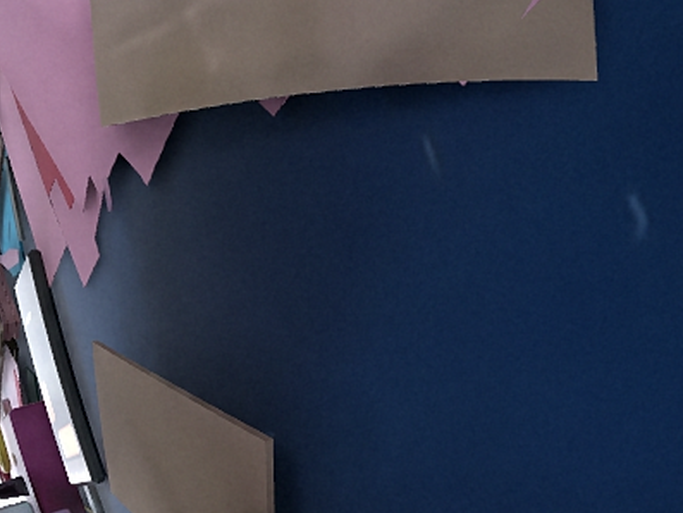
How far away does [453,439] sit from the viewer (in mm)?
128

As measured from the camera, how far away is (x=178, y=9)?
0.16 meters

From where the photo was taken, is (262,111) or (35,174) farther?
(35,174)

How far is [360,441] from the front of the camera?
0.493 ft

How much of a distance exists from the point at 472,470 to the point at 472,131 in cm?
7.7

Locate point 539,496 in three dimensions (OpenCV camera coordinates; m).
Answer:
(0.045, 0.051, 0.112)

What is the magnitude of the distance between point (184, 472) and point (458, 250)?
122 millimetres

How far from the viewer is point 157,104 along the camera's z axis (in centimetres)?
17.4

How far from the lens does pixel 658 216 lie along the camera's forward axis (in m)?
0.09

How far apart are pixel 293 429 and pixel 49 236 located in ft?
0.79

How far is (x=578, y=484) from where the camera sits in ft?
0.34

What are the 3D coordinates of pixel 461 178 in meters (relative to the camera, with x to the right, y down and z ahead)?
(0.026, -0.017, 0.120)

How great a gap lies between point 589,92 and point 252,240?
0.362 ft

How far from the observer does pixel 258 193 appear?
170 mm

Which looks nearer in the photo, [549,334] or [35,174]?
[549,334]

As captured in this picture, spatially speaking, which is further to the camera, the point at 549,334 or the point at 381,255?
the point at 381,255

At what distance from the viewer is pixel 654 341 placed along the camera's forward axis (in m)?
0.09
